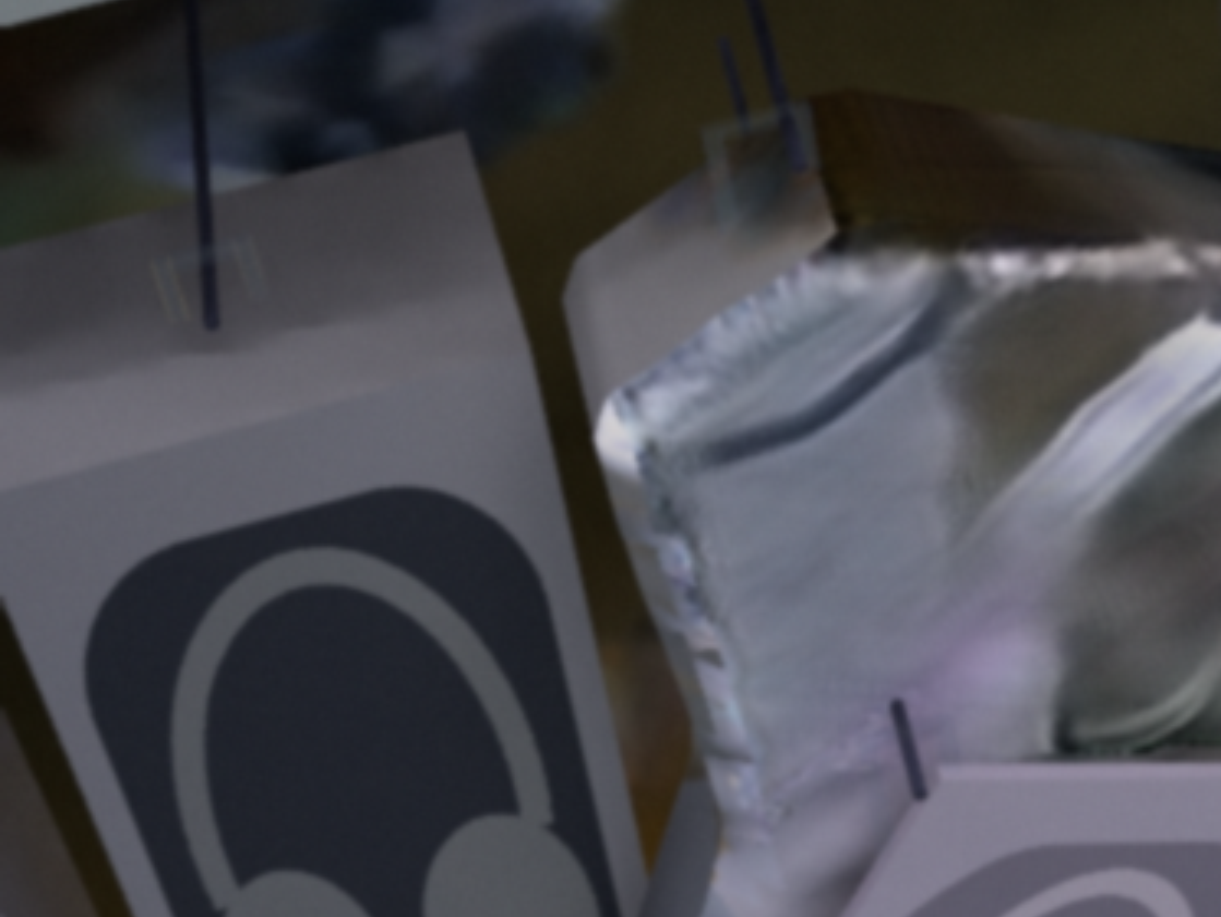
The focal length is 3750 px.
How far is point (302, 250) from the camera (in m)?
0.700
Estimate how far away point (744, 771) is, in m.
0.706
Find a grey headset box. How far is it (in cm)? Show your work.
Location: (256, 519)
Endpoints: (59, 740), (585, 604)
Apparent size = √((585 − 59)² + (740 − 604)²) = 543 px
True size ≈ 10.0 cm
Depth = focal length × true size ÷ apparent size = 3750 × 10.0 ÷ 543 = 69.1 cm
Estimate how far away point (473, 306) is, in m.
0.683
